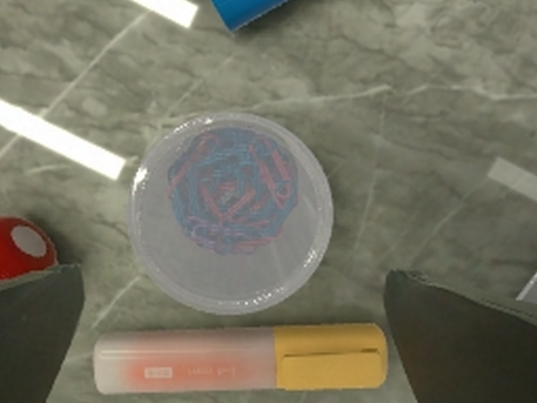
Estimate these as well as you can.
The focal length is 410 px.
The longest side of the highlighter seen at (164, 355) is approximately 71 millimetres.
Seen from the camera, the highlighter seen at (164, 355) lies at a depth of 162 millimetres.
